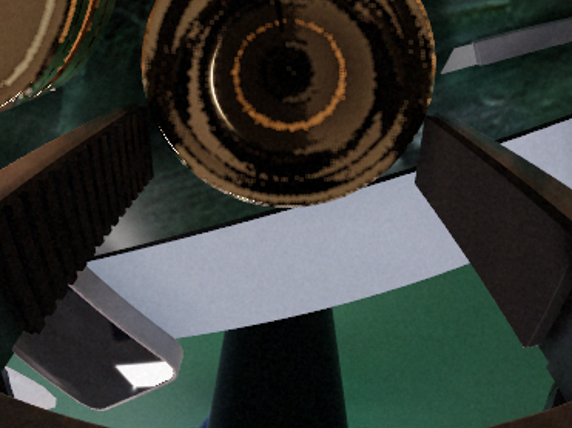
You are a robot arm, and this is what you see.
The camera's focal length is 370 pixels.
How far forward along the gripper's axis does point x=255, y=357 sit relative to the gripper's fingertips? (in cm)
19.8 centimetres
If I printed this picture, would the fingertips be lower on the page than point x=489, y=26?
yes
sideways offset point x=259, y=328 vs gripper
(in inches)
left by 1.5 inches
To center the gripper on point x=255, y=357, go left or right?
left
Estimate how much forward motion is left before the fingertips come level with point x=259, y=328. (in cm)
25.0 centimetres
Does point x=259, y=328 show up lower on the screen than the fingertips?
yes
